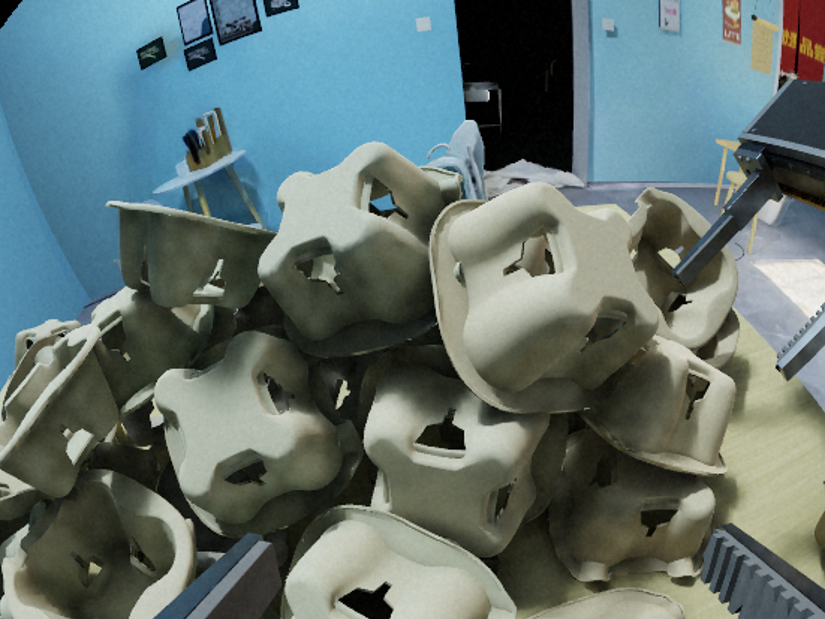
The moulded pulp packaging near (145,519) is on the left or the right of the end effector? left
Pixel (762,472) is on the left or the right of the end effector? right
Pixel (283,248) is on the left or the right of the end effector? left
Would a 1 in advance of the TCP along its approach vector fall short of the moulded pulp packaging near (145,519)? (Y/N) Y
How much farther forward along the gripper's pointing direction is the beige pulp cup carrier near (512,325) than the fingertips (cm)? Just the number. 7.4
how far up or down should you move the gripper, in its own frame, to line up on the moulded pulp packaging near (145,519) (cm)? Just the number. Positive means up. -4.1
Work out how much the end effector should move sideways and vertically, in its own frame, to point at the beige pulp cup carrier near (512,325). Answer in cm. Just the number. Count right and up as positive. [1.0, 4.9]
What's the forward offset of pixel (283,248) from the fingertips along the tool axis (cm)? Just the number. 8.9
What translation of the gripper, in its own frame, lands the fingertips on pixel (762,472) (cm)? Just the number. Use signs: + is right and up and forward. [20.2, -4.8, 14.2]
